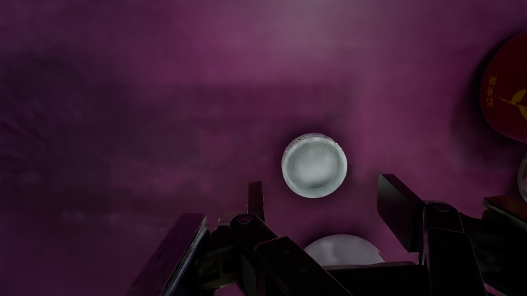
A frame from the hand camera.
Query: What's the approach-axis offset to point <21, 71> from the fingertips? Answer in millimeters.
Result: about 41 millimeters
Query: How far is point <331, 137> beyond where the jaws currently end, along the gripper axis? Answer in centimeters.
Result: about 4.0 centimeters
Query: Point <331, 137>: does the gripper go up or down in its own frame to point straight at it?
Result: up
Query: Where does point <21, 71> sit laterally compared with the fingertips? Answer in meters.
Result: left: 0.167 meters
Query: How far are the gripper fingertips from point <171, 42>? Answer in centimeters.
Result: about 11.7 centimeters
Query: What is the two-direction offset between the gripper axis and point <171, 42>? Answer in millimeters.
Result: left: 80 millimeters / up: 75 millimeters
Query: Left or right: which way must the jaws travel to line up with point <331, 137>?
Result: right
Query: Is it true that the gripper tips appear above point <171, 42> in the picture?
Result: no
